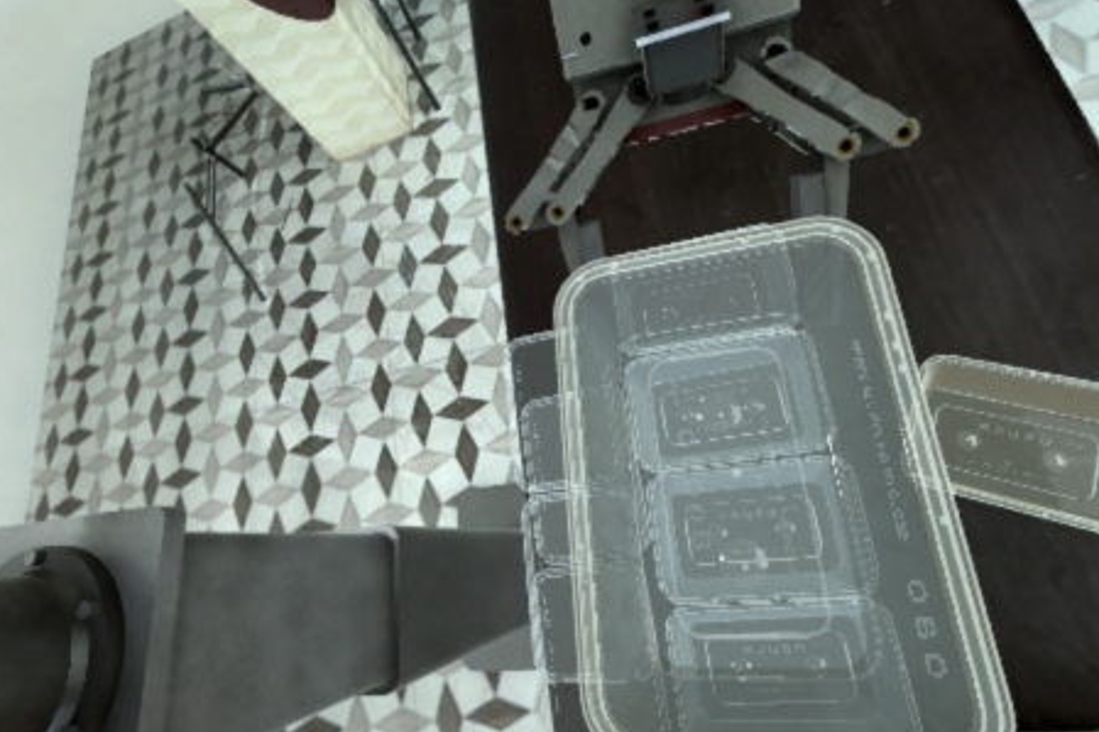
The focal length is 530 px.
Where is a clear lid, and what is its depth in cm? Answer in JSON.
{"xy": [784, 549], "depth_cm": 16.6}
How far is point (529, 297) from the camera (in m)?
0.629
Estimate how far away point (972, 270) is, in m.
0.494
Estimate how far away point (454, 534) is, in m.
0.674
